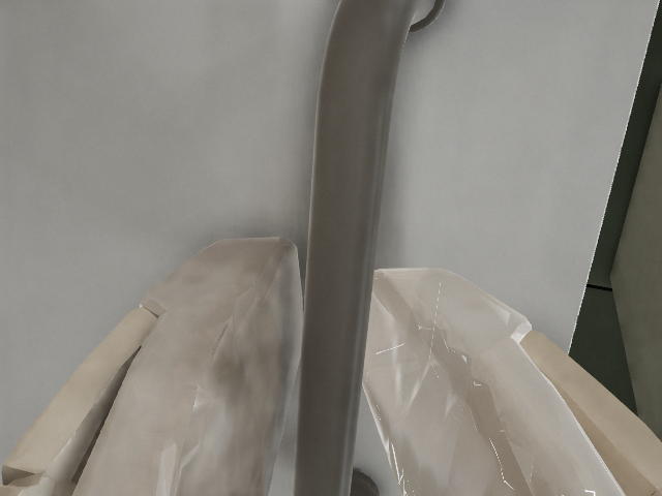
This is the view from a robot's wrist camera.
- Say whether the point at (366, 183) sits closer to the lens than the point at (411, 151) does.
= Yep.
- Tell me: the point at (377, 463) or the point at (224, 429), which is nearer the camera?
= point at (224, 429)
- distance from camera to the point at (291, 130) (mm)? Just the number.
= 102
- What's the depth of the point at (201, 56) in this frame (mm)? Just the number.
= 102
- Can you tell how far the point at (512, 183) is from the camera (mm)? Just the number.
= 96
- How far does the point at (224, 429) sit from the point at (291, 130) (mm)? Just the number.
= 53
